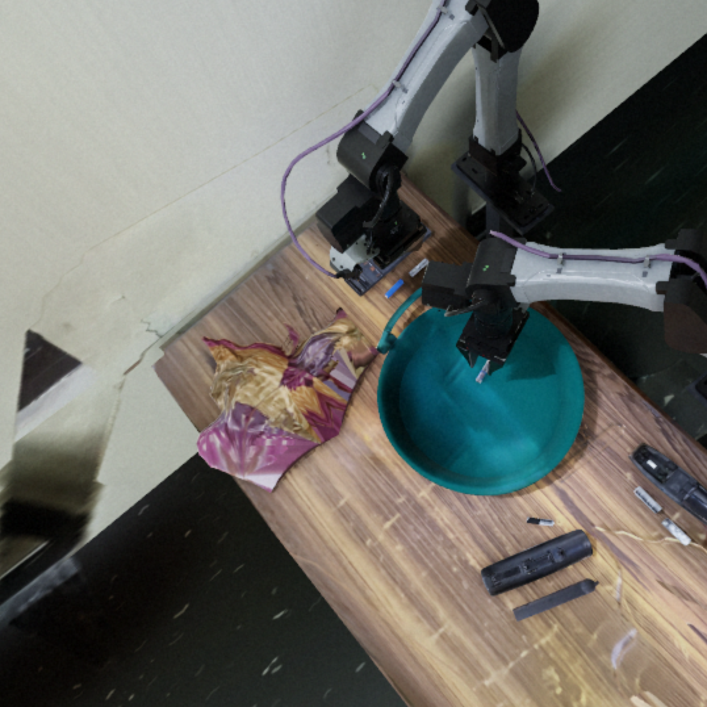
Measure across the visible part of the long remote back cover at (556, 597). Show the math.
Real size ≈ 14.4 cm
Edges: (515, 615), (597, 581)
Size in pixels = √((597 - 515)² + (615 - 581)²) = 89 px
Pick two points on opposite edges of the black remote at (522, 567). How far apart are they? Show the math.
Real size ≈ 18.3 cm
Edges: (485, 584), (588, 540)
Size in pixels = √((588 - 485)² + (584 - 540)²) = 112 px
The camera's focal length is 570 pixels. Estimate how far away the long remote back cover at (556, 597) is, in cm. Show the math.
Distance = focal length × real size / size in pixels = 570 × 14.4 / 89 = 92.2 cm
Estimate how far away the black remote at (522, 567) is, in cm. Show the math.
Distance = focal length × real size / size in pixels = 570 × 18.3 / 112 = 93.1 cm
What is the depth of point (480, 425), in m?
1.013
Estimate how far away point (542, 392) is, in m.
1.008
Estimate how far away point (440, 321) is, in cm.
104.7
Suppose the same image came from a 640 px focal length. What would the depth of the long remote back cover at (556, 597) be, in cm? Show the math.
Distance = focal length × real size / size in pixels = 640 × 14.4 / 89 = 103.6 cm
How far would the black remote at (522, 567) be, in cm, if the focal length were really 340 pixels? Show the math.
Distance = focal length × real size / size in pixels = 340 × 18.3 / 112 = 55.6 cm
